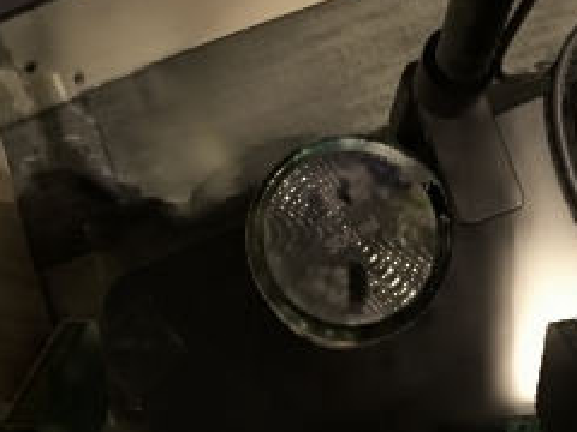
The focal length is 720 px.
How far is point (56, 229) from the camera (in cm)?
122.6
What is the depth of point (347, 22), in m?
1.322
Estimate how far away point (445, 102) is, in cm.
26.0
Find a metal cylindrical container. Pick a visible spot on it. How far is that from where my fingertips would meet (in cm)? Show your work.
Where the fingertips would meet: pixel (319, 329), depth ≈ 14.6 cm
Metal cylindrical container: pixel (328, 214), depth ≈ 20.6 cm
Ahead = object depth − fingertip depth = 20.6 − 14.6 = 6.0 cm
Right of the fingertips ≈ 0.4 cm
Down from the fingertips ≈ -2.1 cm
Total distance = √(ahead² + right² + down²) = √(6.0² + 0.4² + (-2.1)²) = 6.4 cm
